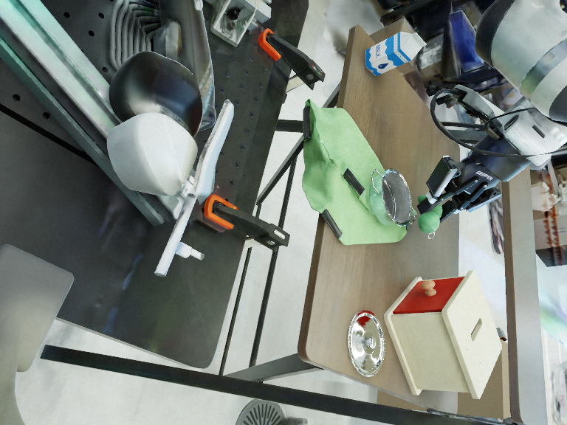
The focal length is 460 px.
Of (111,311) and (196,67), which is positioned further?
(196,67)

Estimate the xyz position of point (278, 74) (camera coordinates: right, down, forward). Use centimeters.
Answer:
(-0.7, -19.6, 65.5)

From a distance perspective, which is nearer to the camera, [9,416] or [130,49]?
[9,416]

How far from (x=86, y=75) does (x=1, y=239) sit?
148 mm

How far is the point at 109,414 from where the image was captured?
1.099m

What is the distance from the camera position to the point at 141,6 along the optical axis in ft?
1.561

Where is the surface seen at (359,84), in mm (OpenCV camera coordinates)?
(137, -232, 835)

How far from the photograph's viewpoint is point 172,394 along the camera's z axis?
1224mm

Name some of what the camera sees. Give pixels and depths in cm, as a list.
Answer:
- pot (384,206): 75.2 cm
- wooden box (438,356): 71.4 cm
- blue white milk carton (395,45): 82.3 cm
- green cloth (326,158): 72.4 cm
- green plush toy (433,220): 74.1 cm

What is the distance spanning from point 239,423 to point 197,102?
3.873ft

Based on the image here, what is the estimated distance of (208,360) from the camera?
1.572ft

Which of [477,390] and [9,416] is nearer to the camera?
[9,416]

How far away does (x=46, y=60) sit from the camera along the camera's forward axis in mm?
361

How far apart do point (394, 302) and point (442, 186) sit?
0.697ft

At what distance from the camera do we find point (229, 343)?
4.362 ft

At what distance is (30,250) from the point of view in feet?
1.233

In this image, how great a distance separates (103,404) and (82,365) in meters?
0.170

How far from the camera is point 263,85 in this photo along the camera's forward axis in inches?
24.04
